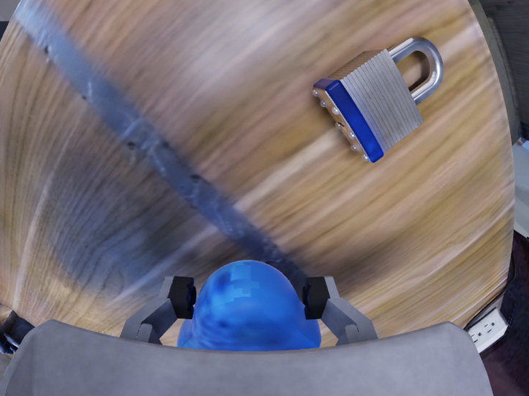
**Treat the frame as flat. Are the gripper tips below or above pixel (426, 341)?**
above

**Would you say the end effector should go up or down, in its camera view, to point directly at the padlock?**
up

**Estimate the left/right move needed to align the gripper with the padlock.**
right: 4.5 centimeters

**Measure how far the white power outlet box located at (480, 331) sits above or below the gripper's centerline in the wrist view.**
down: 21.4 centimeters

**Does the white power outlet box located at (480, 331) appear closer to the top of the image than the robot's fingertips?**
no

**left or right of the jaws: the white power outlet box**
right

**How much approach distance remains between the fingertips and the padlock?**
1.2 centimeters

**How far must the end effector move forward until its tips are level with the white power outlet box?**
1.8 centimeters

